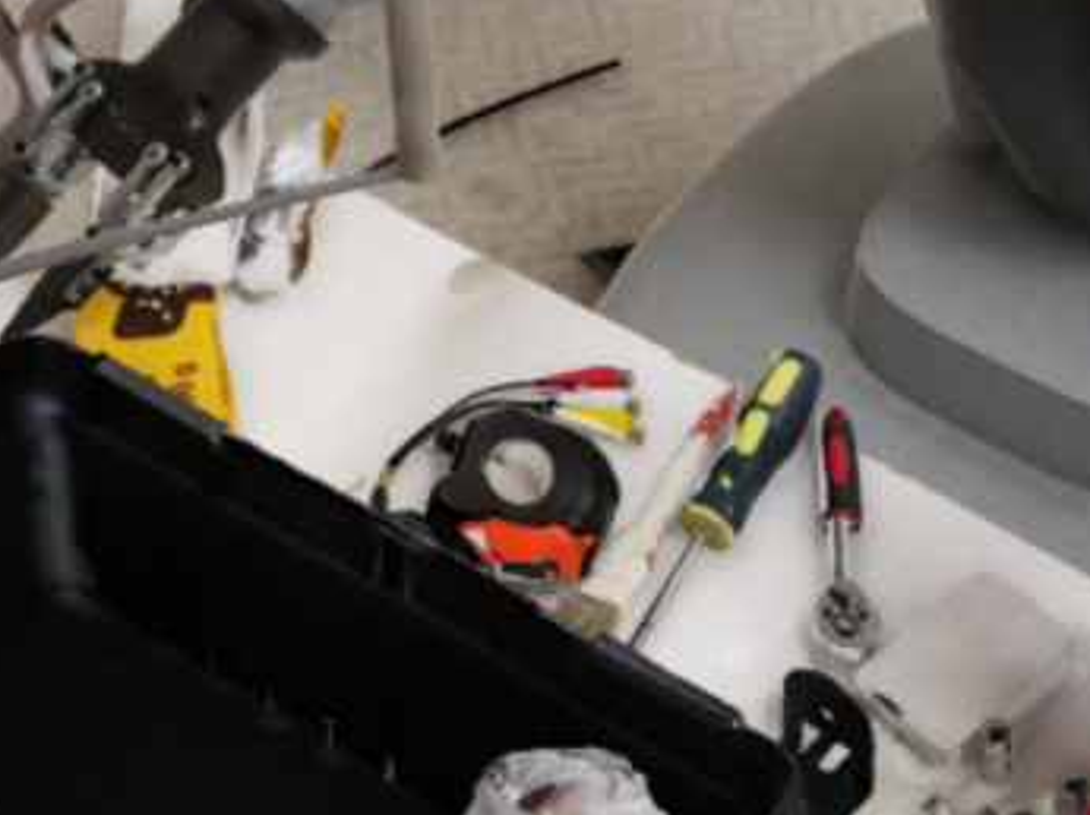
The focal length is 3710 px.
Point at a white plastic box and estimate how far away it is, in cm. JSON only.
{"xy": [939, 658], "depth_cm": 163.1}
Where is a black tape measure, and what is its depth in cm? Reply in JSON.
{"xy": [532, 510], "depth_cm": 164.4}
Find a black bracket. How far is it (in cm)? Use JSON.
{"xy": [819, 813], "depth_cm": 159.8}
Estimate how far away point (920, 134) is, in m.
2.200
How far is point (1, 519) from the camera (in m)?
1.605
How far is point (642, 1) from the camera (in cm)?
265.2
